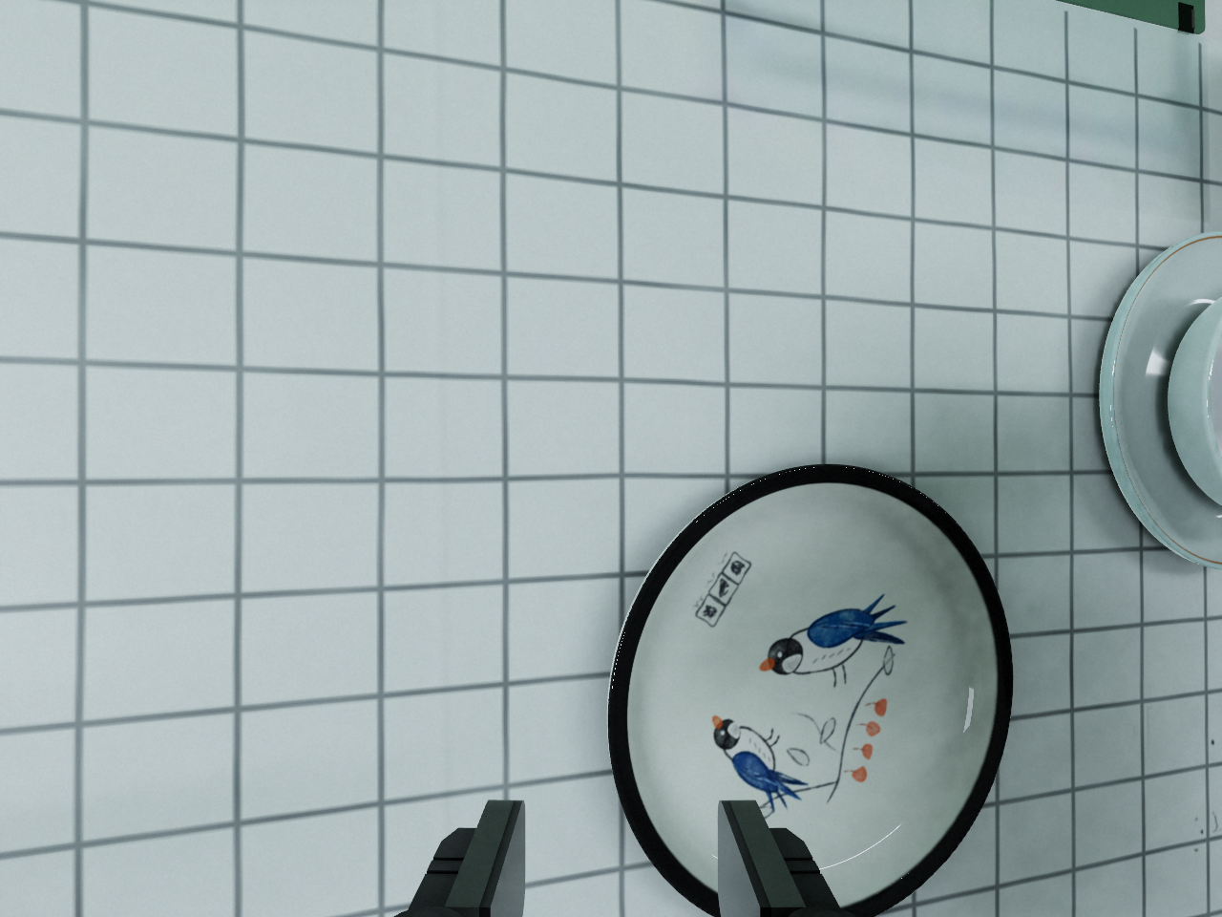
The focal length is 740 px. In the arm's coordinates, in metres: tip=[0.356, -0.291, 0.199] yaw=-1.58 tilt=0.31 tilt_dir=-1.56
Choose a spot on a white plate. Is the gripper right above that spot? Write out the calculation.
White plate: at (810, 618)
Going straight down, the gripper lands at: (495, 662)
Error right in the image ≈ 0.133 m
Error up in the image ≈ 0.009 m
Image right, in the arm's axes = (cos(yaw), sin(yaw)) = (cos(-1.58), sin(-1.58)) = (-0.009, -1.000)
Image up, in the arm's axes = (-sin(yaw), cos(yaw)) = (1.000, -0.009)
Move = error right * image right + error up * image up = 0.133 * (-0.009, -1.000) + 0.009 * (1.000, -0.009) = (0.008, -0.133) m
Goal = tip + move = (0.356, -0.291) + (0.008, -0.133) = (0.364, -0.424) m
Distance to move = sqrt(0.008^2 + (-0.133)^2) = 0.133 m
Lined up (within 0.02 m)? 0.133 >= 0.02, so no
